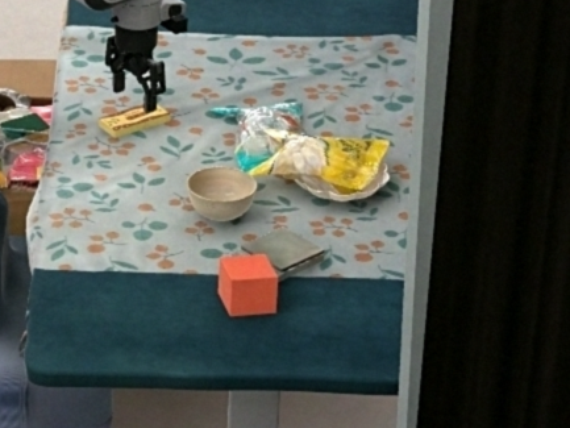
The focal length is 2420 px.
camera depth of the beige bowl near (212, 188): 4.08 m
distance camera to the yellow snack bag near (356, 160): 4.14 m
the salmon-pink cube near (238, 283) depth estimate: 3.75 m
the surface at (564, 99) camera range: 3.40 m
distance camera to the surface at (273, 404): 3.84 m
